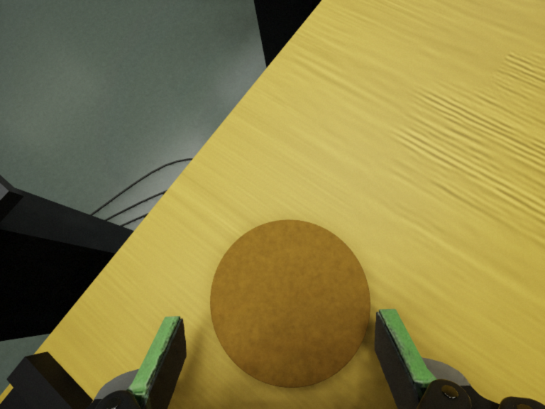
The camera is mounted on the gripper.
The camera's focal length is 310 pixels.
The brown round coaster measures 9 centimeters across.
